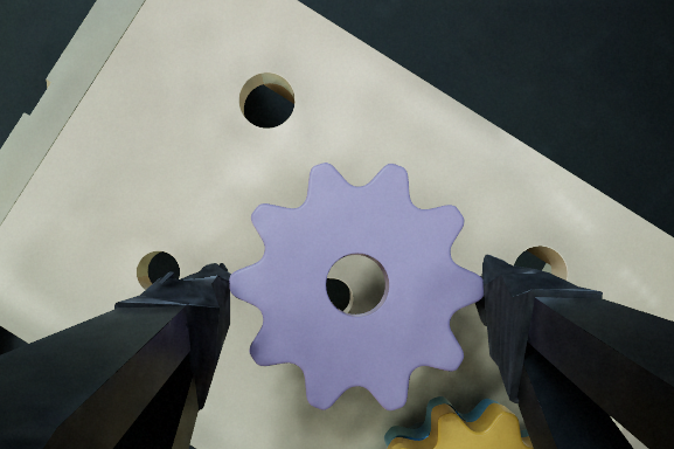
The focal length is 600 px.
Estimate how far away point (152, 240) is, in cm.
17.2
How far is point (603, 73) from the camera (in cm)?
30.5
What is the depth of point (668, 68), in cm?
30.6
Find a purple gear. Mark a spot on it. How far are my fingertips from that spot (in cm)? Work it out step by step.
Where the fingertips would meet: at (355, 273), depth ≈ 13.6 cm
Purple gear: at (290, 327), depth ≈ 12.6 cm
Forward = object depth - fingertip depth = 12.6 - 13.6 = -1.0 cm
Right of the fingertips ≈ -1.4 cm
Down from the fingertips ≈ 1.1 cm
Straight-line distance = sqrt(forward^2 + right^2 + down^2) = sqrt((-1.0)^2 + (-1.4)^2 + 1.1^2) = 2.0 cm
